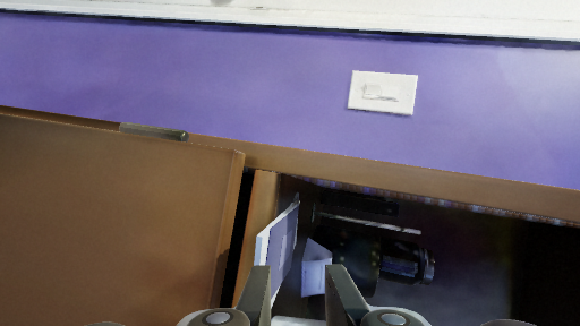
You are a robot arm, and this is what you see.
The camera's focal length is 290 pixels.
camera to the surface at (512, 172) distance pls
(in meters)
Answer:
approximately 0.512 m
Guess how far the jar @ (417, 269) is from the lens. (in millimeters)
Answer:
approximately 413 mm
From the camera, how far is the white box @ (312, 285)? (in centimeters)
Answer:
approximately 37.7 cm
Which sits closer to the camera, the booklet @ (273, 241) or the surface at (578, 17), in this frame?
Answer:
the booklet @ (273, 241)
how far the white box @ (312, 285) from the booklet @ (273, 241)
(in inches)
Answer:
approximately 10.2 in
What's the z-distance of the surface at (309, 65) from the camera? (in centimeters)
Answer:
approximately 60.2 cm
